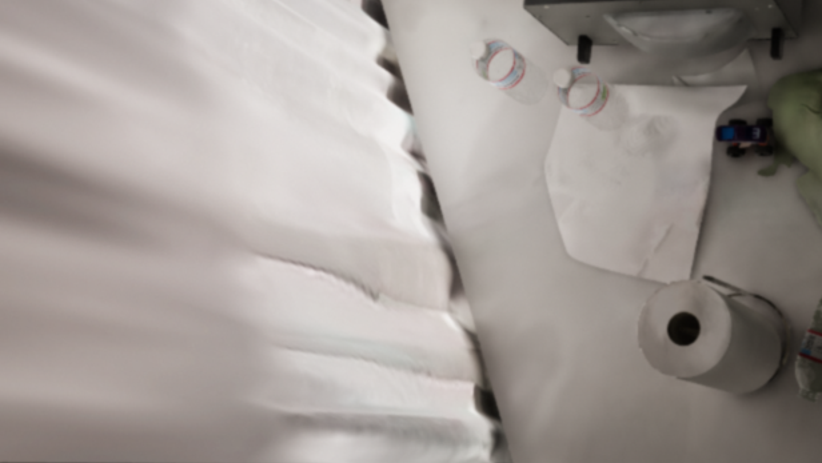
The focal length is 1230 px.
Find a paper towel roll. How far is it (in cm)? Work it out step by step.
Position in the image: (743, 358)
Edge pixels: (687, 381), (729, 297)
Size in pixels = √((729 - 687)² + (381 - 297)²) = 94 px
Real size ≈ 11.7 cm
Depth = focal length · real size / size in pixels = 1230 · 11.7 / 94 = 153.1 cm
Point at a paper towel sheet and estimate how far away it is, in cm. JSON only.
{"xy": [609, 183], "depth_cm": 185.2}
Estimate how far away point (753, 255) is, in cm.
175.3
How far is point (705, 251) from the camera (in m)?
1.783
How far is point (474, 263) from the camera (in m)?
1.937
